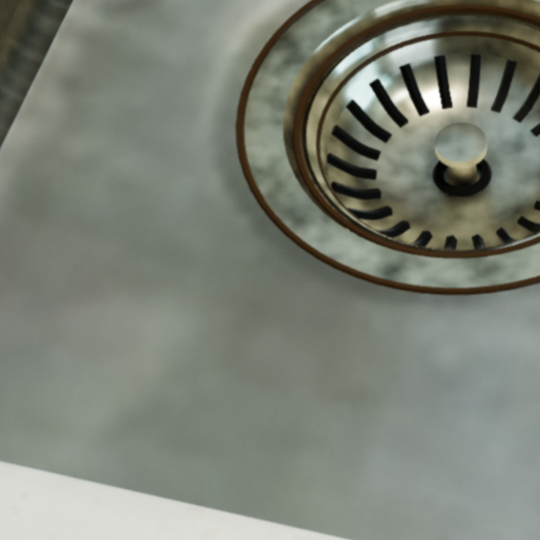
Let me check the distance from pixel (338, 304) to pixel (31, 183). (Unit: m) Just the number. Answer: 0.087
What's the spatial distance between pixel (256, 153) and pixel (450, 464) (m)? Just the number. Answer: 0.105
Find the depth of pixel (338, 304). (Unit: m) Just the number. Answer: 0.601
Using depth, how far is pixel (212, 245) from pixel (18, 52) (m)? Just the number. Answer: 0.082
Find the distance between pixel (31, 183) and the camera. (Unit: m) Just the number. Answer: 0.633
Give me the depth of pixel (256, 153). (Unit: m) Just the number. Answer: 0.633
the camera and pixel (212, 245) less than 0.2 meters apart? Answer: Nope.
